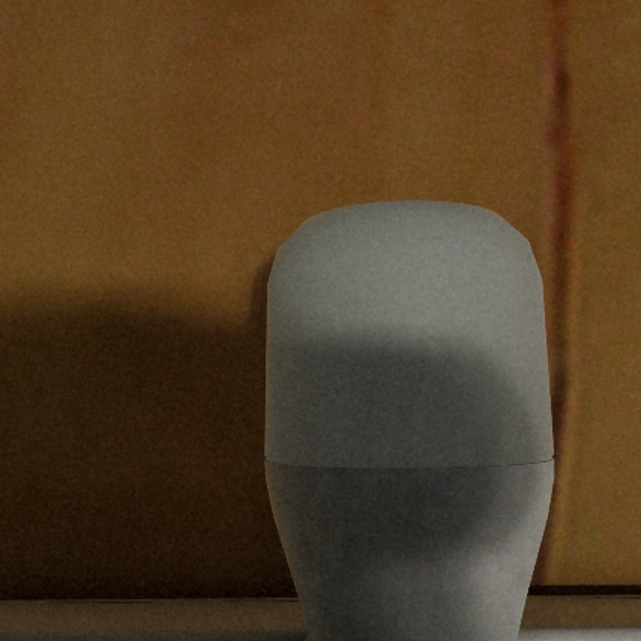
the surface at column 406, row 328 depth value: 109 mm.
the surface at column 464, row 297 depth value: 110 mm.
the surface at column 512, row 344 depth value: 113 mm.
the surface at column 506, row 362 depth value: 112 mm.
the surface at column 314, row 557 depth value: 114 mm.
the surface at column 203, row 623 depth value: 166 mm.
